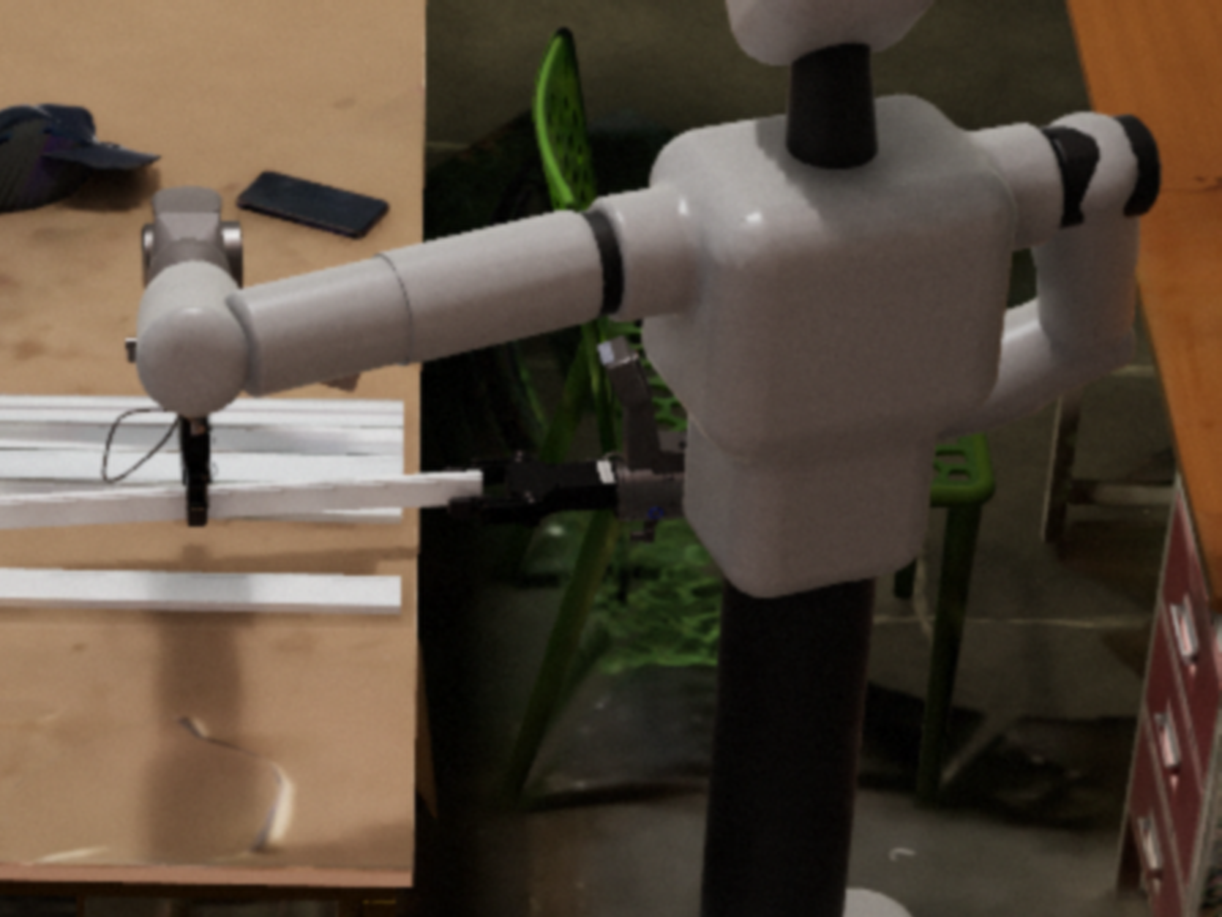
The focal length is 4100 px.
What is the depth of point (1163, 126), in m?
4.327
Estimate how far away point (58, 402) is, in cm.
381.0
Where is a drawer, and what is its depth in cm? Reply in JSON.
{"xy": [1187, 623], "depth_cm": 400.0}
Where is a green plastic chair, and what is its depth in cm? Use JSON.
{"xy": [934, 746], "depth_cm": 449.3}
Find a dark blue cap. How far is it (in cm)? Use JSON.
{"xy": [9, 148], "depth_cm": 409.1}
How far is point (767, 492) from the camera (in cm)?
332.5
